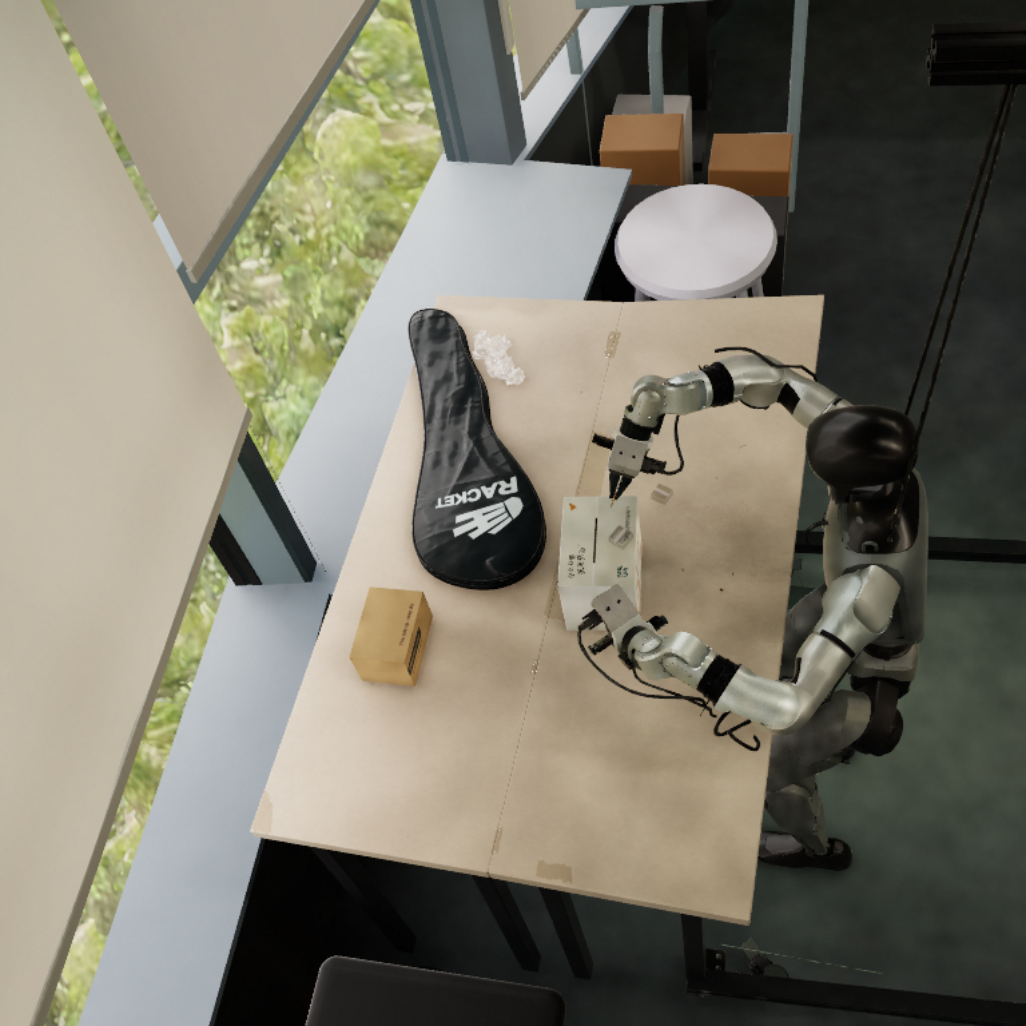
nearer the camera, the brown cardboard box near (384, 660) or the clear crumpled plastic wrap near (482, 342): The brown cardboard box.
